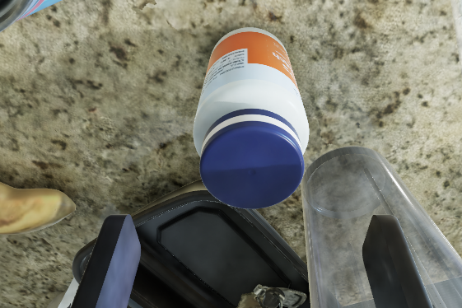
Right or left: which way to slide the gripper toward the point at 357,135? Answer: Right
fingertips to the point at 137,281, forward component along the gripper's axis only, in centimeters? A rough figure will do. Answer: About 8 centimetres
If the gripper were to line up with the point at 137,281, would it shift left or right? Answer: Left
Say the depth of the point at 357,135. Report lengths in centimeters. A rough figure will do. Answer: About 25 centimetres
